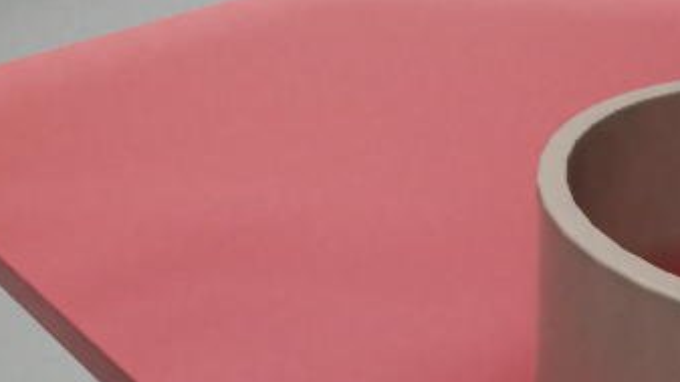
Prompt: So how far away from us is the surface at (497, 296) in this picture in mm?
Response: ~201 mm

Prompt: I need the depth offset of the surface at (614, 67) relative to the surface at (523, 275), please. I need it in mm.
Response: ~106 mm

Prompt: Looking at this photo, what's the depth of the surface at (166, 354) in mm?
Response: ~195 mm

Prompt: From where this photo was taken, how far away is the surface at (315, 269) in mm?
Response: ~218 mm

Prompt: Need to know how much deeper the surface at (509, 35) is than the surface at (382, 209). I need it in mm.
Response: ~111 mm

